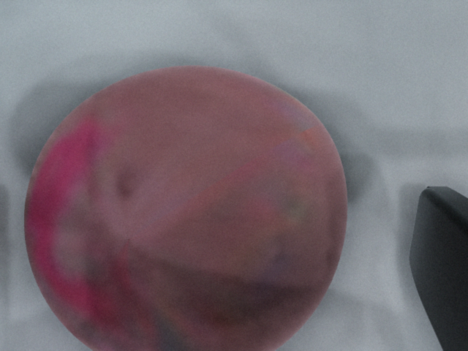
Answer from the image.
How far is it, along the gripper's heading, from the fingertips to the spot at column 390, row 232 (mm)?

12 mm.

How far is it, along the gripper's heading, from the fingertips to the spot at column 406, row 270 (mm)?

8 mm.

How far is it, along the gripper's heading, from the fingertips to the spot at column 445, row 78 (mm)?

31 mm.

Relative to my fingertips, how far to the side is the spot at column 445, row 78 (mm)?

63 mm to the right.

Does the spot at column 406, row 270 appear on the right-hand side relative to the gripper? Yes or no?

Yes.

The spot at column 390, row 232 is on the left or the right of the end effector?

Right.

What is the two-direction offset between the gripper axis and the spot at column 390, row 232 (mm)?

49 mm to the right / 11 mm down.

